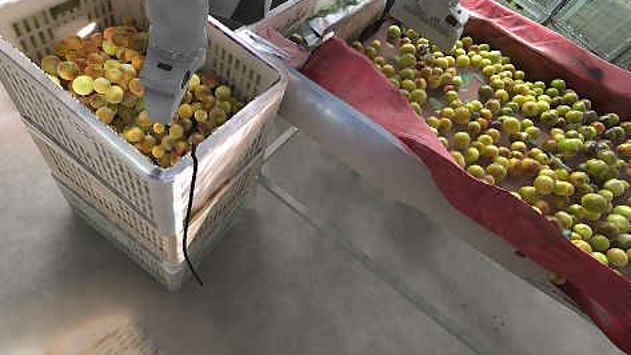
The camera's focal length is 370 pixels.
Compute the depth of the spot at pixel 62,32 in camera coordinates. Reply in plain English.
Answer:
Along the camera's viewing axis, the spot at pixel 62,32 is 0.753 m out.
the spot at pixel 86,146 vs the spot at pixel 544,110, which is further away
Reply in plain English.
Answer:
As for the spot at pixel 86,146 and the spot at pixel 544,110, the farther away is the spot at pixel 544,110.
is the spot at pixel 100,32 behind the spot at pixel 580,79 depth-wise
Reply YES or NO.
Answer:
NO
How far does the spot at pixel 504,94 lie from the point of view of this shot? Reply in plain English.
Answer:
The distance from the camera to the spot at pixel 504,94 is 1.008 m.
